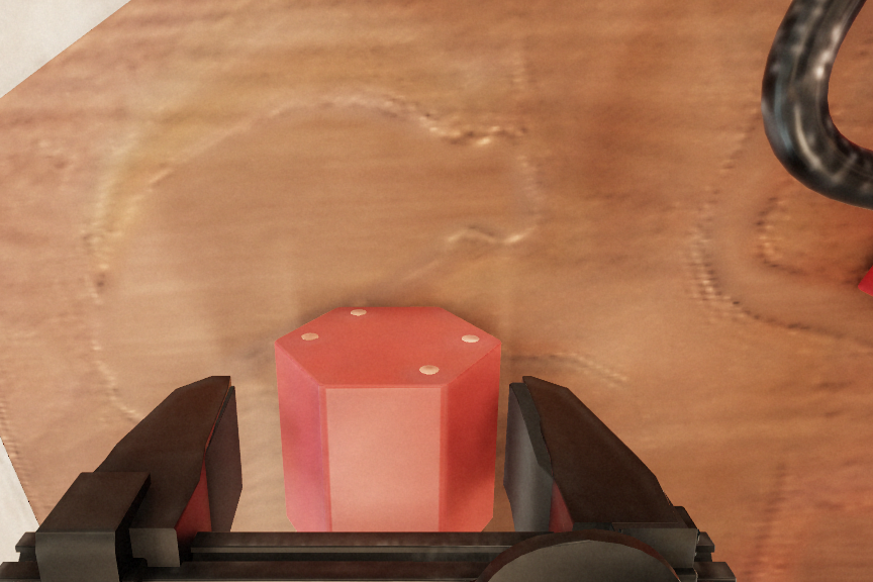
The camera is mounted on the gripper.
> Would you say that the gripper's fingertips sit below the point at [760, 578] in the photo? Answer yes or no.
no
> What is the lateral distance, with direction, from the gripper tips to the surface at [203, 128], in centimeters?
left 3 cm
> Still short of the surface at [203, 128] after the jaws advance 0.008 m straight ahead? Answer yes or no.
yes
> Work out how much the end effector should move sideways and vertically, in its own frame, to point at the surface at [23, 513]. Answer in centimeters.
left 8 cm, then down 4 cm
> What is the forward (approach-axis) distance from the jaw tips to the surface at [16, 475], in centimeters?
2 cm
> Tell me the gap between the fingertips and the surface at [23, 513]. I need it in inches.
4 in
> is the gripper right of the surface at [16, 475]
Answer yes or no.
yes
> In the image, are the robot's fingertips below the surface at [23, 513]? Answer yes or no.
no
